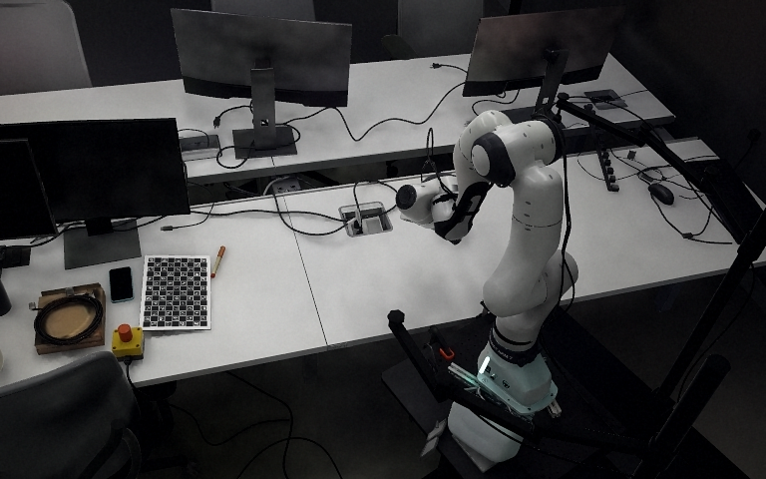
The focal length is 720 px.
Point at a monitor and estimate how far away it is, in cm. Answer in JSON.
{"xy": [279, 67], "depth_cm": 253.2}
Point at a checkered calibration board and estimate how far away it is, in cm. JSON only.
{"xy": [168, 278], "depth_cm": 220.6}
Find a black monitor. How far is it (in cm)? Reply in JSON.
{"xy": [93, 188], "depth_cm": 213.1}
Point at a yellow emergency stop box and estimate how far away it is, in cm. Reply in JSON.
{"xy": [126, 345], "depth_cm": 197.2}
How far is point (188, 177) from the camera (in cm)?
256.9
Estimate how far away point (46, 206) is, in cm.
203.9
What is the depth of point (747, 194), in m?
2.711
